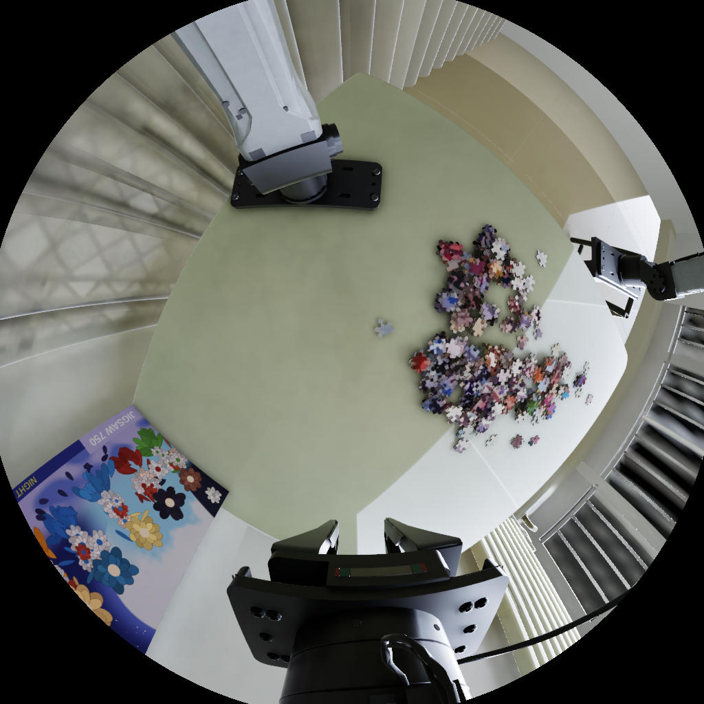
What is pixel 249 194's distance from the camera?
27.1 cm

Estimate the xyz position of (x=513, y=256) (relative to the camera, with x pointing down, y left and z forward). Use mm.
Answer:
(-140, -236, 298)

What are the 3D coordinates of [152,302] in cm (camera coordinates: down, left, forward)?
(-15.3, 62.3, 60.6)

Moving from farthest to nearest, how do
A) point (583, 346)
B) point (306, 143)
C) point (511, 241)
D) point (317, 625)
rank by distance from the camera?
point (583, 346)
point (511, 241)
point (306, 143)
point (317, 625)

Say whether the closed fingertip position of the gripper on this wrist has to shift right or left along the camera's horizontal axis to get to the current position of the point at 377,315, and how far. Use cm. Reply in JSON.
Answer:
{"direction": "right", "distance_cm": 2.5}

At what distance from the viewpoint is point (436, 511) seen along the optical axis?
39.8cm

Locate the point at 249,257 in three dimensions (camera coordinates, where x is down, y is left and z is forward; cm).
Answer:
(-12.6, 13.7, 30.2)

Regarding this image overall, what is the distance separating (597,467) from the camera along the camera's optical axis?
965 millimetres

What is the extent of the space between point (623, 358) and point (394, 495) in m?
0.59

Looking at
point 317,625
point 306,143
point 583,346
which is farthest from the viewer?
point 583,346

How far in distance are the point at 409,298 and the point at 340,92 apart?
0.35 m

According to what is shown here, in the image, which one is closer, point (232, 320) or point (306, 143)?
point (306, 143)

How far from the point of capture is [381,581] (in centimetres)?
6.1

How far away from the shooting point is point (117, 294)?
0.40 meters

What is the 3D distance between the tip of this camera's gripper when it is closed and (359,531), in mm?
345

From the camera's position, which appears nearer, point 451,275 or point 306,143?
point 306,143

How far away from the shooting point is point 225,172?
0.51 m

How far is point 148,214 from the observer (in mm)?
373

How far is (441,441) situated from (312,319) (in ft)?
0.87

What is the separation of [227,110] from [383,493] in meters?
0.50

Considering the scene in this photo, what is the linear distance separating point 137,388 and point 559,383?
0.77 metres

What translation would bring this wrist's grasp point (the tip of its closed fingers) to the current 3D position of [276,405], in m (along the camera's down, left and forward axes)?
(-0.046, 0.116, 0.200)

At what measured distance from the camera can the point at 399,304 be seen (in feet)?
1.04

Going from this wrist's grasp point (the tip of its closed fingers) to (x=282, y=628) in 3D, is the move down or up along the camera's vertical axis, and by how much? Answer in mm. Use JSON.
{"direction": "up", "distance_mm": 22}

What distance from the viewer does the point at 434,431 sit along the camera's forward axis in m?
0.36

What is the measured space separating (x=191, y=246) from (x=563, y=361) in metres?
0.95

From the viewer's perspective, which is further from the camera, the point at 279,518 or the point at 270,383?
the point at 279,518
